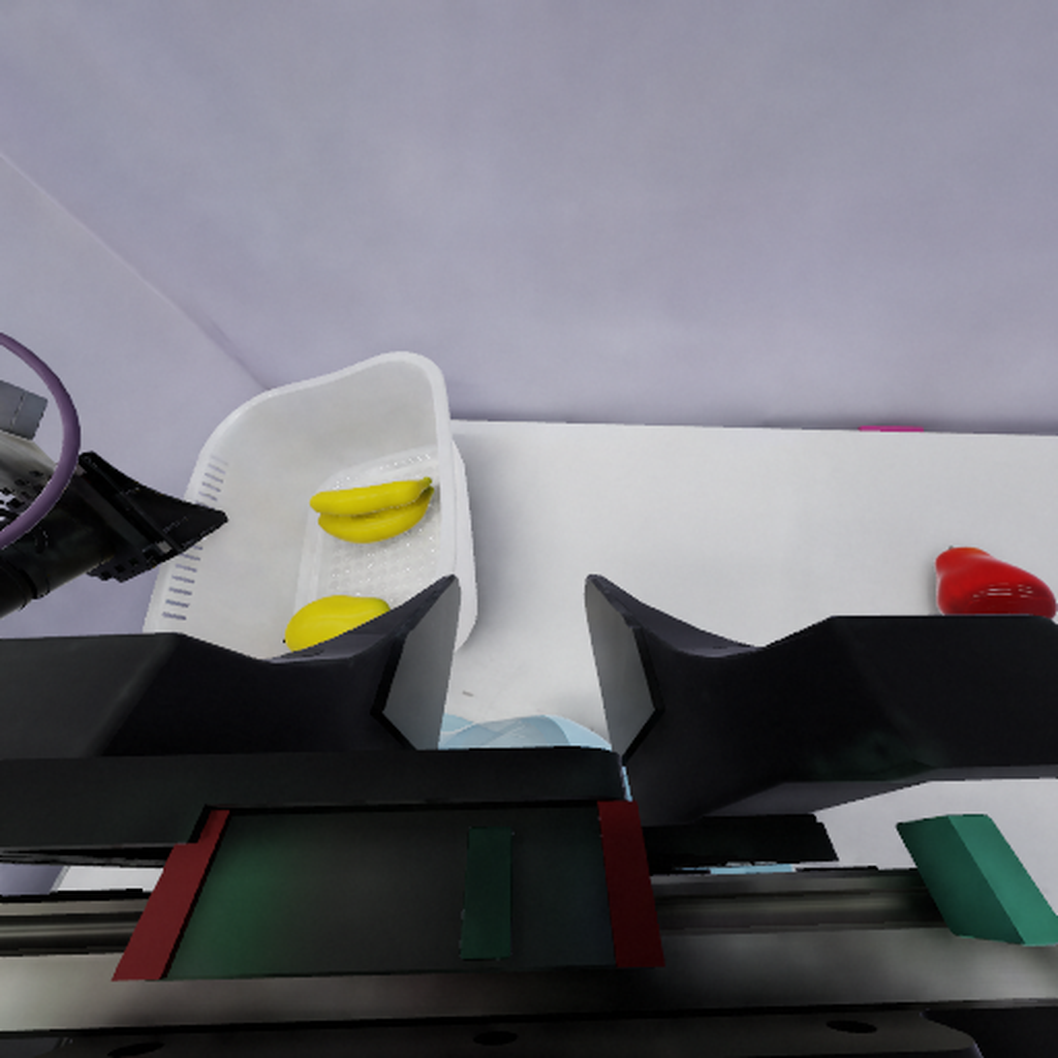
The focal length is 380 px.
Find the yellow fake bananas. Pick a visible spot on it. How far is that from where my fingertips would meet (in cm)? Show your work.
Where the fingertips would meet: pixel (521, 572), depth ≈ 14.4 cm
Yellow fake bananas: pixel (354, 515), depth ≈ 47.8 cm
Ahead = object depth - fingertip depth = 47.8 - 14.4 = 33.4 cm
Right of the fingertips ≈ -21.6 cm
Down from the fingertips ≈ -3.3 cm
Distance = √(ahead² + right² + down²) = √(33.4² + (-21.6)² + (-3.3)²) = 39.9 cm
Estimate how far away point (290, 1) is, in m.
0.232
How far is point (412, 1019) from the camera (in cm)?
2.4
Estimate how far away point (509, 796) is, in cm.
2.6
